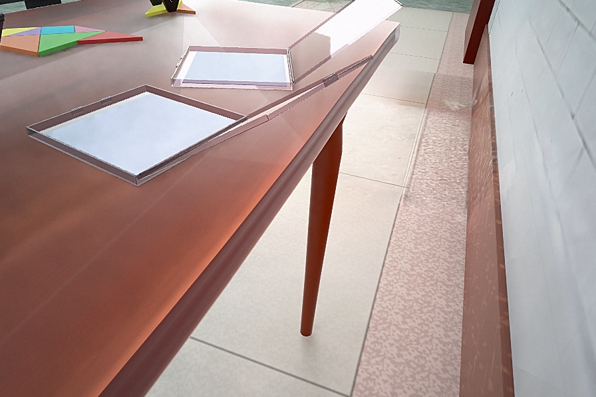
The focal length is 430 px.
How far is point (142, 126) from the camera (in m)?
0.332
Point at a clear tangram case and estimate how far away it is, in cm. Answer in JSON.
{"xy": [242, 62], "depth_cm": 46.8}
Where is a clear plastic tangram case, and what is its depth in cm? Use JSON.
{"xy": [175, 130], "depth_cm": 32.8}
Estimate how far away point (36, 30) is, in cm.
53.2
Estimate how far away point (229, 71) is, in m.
0.442
